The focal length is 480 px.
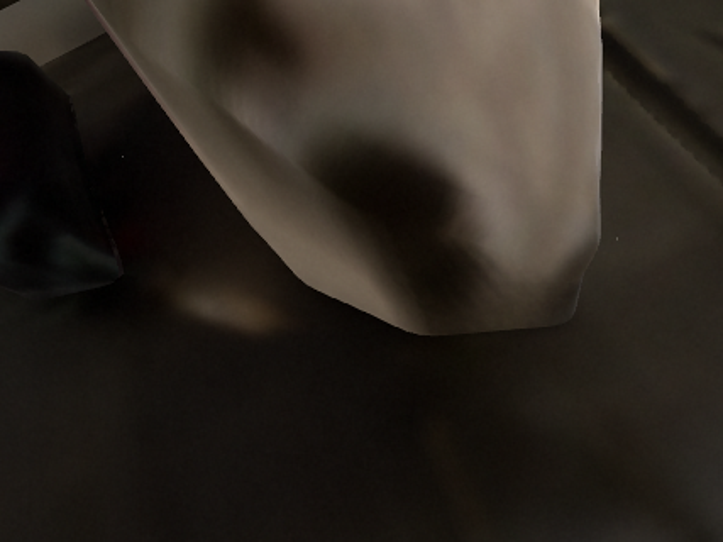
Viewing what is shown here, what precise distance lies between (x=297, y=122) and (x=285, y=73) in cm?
1.4

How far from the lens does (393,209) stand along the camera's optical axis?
0.162 metres

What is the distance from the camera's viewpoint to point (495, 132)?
0.156 meters

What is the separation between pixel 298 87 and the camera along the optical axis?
0.452ft

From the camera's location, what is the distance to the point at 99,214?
36.3 centimetres

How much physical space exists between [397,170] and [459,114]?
26mm

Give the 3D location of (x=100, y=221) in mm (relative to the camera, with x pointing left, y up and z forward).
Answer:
(187, 36, 358)

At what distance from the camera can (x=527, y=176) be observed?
166 mm

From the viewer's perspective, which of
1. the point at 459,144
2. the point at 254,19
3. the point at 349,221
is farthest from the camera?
the point at 349,221

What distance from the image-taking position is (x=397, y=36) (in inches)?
5.41

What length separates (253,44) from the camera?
5.28 inches

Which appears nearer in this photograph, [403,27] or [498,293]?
[403,27]

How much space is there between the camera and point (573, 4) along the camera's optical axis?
0.616ft

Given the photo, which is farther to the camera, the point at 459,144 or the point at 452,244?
the point at 452,244

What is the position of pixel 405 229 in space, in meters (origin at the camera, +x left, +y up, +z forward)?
(-0.016, 0.015, 0.170)

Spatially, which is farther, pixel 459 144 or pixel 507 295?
pixel 507 295

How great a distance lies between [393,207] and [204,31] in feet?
0.246

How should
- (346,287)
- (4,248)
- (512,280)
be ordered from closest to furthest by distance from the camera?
(512,280) < (346,287) < (4,248)

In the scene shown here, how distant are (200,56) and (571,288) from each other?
0.167 metres

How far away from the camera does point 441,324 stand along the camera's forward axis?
0.243 meters

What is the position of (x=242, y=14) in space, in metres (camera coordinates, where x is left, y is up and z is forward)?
(0.032, 0.069, 0.131)

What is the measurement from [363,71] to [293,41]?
2.0 cm

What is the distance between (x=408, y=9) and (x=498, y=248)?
88 millimetres
